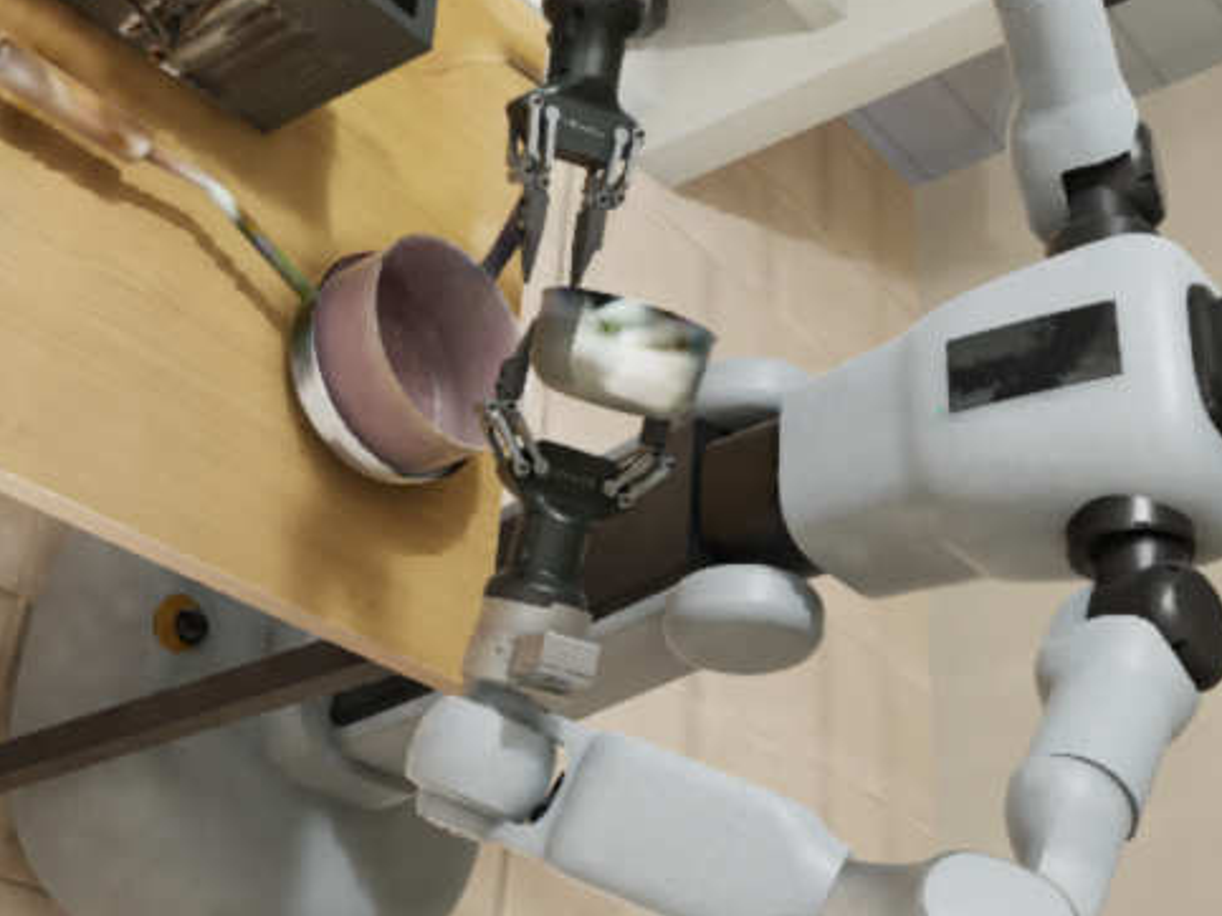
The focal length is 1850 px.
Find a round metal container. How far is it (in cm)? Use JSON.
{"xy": [638, 373], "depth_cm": 119.3}
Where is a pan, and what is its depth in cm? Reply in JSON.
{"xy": [51, 84], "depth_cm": 127.1}
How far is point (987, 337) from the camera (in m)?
1.502
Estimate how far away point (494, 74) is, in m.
1.809
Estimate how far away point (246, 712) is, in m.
1.635
